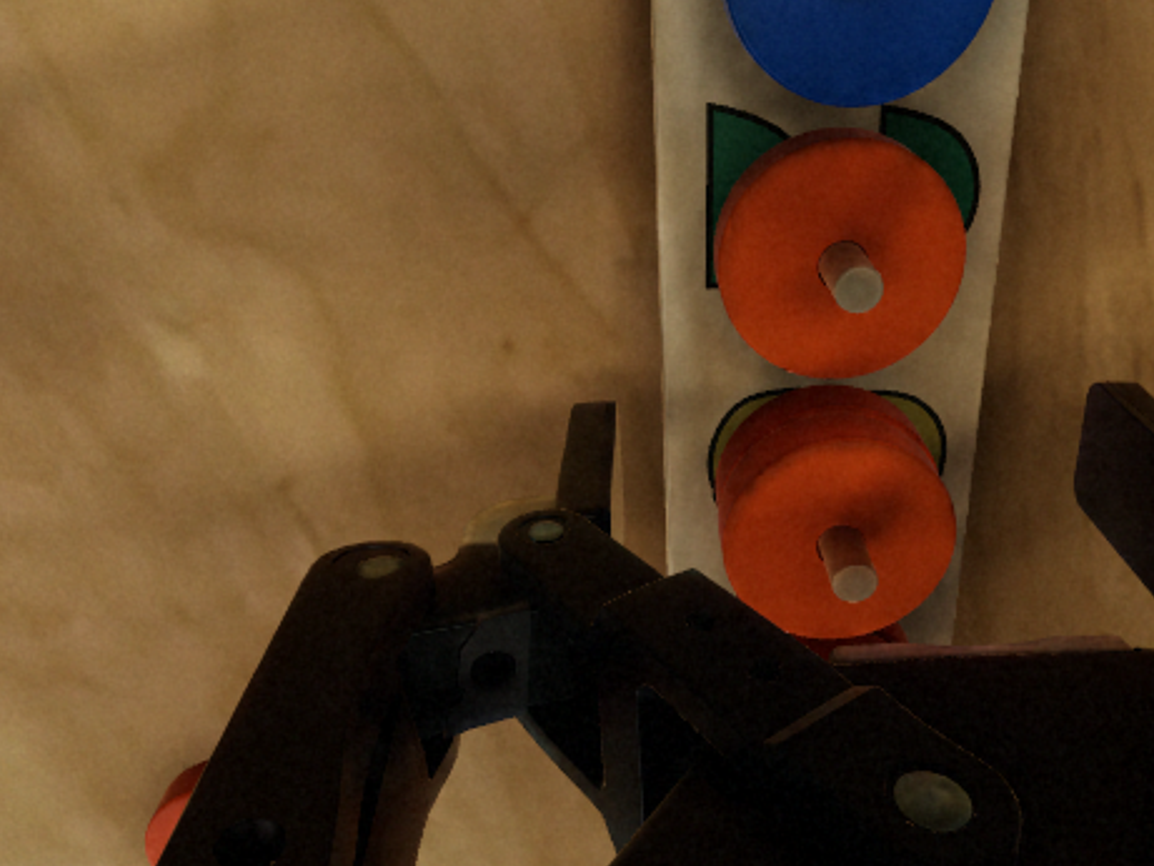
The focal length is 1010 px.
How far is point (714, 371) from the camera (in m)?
0.165
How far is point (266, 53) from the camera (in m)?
0.153
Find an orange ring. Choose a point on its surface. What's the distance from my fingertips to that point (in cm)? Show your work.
Where the fingertips would meet: at (836, 421), depth ~ 17.3 cm
Orange ring: at (782, 299), depth ~ 14.9 cm
Forward = object depth - fingertip depth = 14.9 - 17.3 = -2.4 cm
Right of the fingertips ~ -1.2 cm
Down from the fingertips ~ -1.8 cm
Straight-line distance = sqrt(forward**2 + right**2 + down**2) = sqrt((-2.4)**2 + (-1.2)**2 + (-1.8)**2) = 3.2 cm
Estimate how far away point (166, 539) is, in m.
0.188
